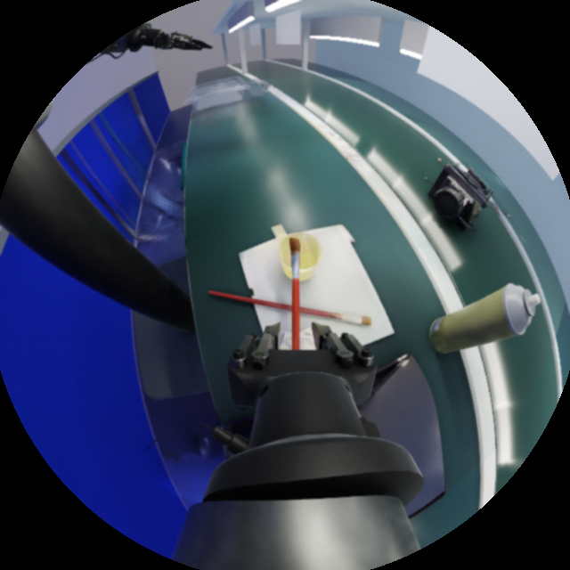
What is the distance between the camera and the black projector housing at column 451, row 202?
Maybe 0.297 metres.
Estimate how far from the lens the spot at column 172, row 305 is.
0.493 metres or so.
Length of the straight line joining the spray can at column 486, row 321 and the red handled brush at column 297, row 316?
The distance is about 0.244 metres.
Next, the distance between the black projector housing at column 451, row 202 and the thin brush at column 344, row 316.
Roughly 0.334 metres in a straight line.
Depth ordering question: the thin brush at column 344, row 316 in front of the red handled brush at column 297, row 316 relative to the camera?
Nope
